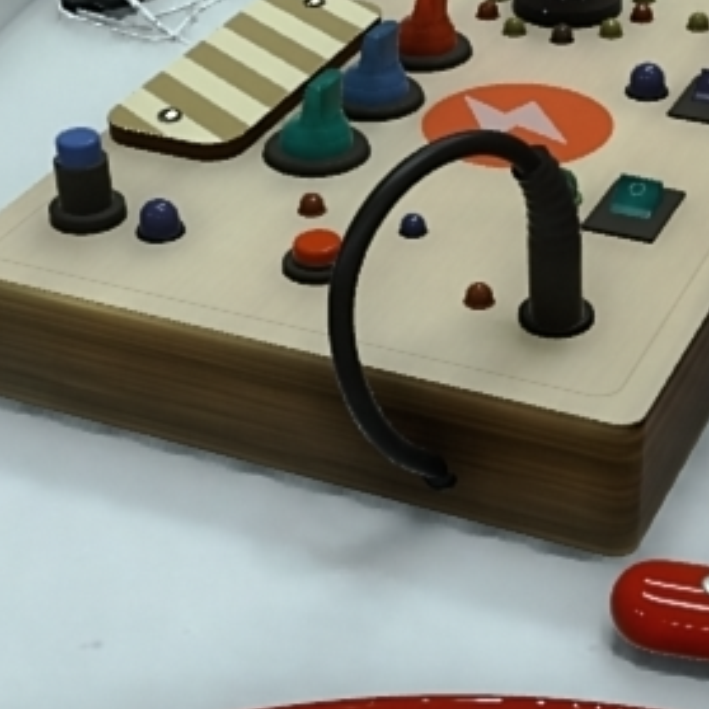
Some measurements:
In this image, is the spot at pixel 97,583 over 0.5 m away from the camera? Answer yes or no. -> no
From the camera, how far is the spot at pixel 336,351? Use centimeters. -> roughly 29.3 cm
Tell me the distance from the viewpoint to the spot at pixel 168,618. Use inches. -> roughly 12.2 in
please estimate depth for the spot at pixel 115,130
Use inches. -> roughly 15.6 in
